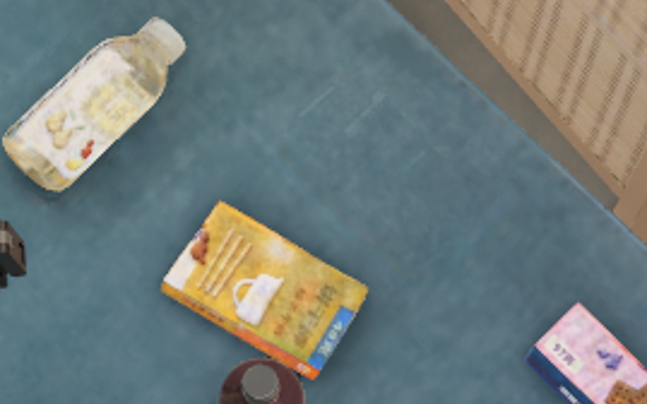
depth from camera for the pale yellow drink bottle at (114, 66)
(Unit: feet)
About 6.3 ft from the camera.
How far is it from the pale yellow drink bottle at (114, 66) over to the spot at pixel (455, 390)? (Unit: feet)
About 1.3 ft apart.
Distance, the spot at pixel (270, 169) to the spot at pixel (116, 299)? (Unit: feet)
Estimated: 0.6 ft.
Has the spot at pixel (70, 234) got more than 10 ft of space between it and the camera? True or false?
False
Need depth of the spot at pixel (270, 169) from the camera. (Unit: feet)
Its depth is about 6.4 ft.
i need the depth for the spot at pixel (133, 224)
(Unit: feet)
About 6.4 ft.
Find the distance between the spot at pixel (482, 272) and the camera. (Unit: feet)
That's 6.3 ft.
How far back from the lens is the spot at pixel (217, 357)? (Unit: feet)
Maybe 6.2 ft.
